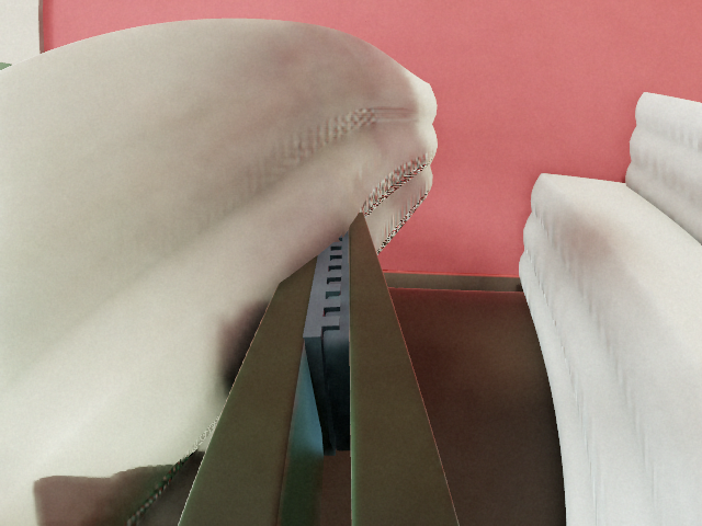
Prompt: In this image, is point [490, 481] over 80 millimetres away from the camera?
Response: yep

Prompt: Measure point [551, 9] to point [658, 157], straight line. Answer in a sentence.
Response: That's roughly 165 millimetres.

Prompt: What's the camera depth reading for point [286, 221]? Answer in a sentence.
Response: Point [286, 221] sits about 53 millimetres away.

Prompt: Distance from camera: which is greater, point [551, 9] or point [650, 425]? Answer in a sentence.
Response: Point [551, 9] lies farther out.

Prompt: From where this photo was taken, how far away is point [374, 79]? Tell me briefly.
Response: Somewhere near 88 millimetres.

